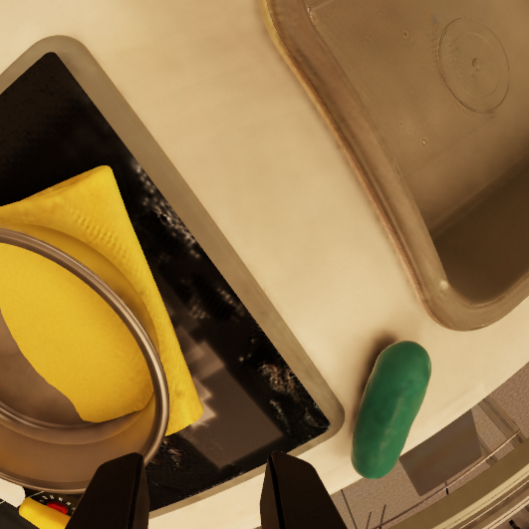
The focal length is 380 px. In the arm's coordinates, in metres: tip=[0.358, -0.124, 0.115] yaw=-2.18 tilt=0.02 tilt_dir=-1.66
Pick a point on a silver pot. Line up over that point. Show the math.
Silver pot: at (30, 438)
Where the gripper would land: (205, 373)
Error right in the picture ≈ -0.072 m
Error up in the picture ≈ -0.027 m
Picture right, in the arm's axes = (cos(yaw), sin(yaw)) = (cos(-2.18), sin(-2.18)) = (-0.572, -0.820)
Picture up, in the arm's axes = (-sin(yaw), cos(yaw)) = (0.820, -0.572)
Move = error right × picture right + error up × picture up = -0.072 × (-0.572, -0.820) + (-0.027) × (0.820, -0.572) = (0.019, 0.074) m
New position = tip + move = (0.358, -0.124) + (0.019, 0.074) = (0.377, -0.050) m
Distance to move = √(0.019² + 0.074²) = 0.076 m
Lined up before moving (within 0.02 m)? 0.076 ≥ 0.02, so no
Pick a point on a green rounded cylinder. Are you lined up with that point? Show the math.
Green rounded cylinder: at (406, 363)
Where the gripper would land: (205, 373)
Error right in the picture ≈ 0.072 m
Error up in the picture ≈ 0.010 m
Picture right, in the arm's axes = (cos(yaw), sin(yaw)) = (cos(-2.18), sin(-2.18)) = (-0.572, -0.820)
Picture up, in the arm's axes = (-sin(yaw), cos(yaw)) = (0.820, -0.572)
Move = error right × picture right + error up × picture up = 0.072 × (-0.572, -0.820) + 0.010 × (0.820, -0.572) = (-0.033, -0.065) m
New position = tip + move = (0.358, -0.124) + (-0.033, -0.065) = (0.325, -0.189) m
Distance to move = √((-0.033)² + (-0.065)²) = 0.073 m
Lined up (within 0.02 m)? 0.073 ≥ 0.02, so no
